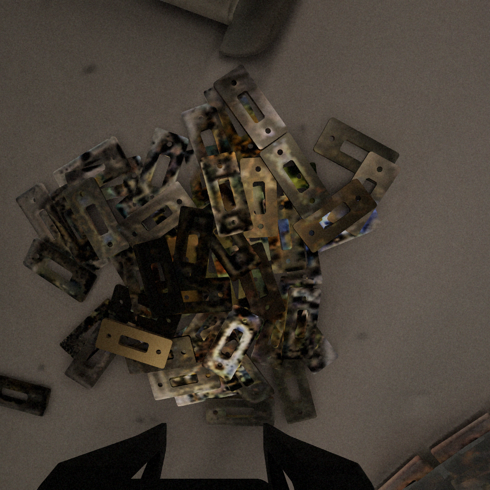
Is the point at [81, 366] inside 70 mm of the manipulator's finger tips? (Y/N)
N
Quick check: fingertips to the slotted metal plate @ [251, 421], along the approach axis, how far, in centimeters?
about 2.6 cm
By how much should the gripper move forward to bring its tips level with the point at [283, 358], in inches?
about 0.4 in
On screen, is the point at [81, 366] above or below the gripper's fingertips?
above
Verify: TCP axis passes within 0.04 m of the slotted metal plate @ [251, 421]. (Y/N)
Y
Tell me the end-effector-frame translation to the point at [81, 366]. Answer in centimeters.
left: 8.7 cm, up: 3.1 cm and forward: 1.8 cm
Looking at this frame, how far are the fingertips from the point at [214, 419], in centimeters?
about 2.7 cm
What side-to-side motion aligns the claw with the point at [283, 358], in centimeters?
right: 4.2 cm
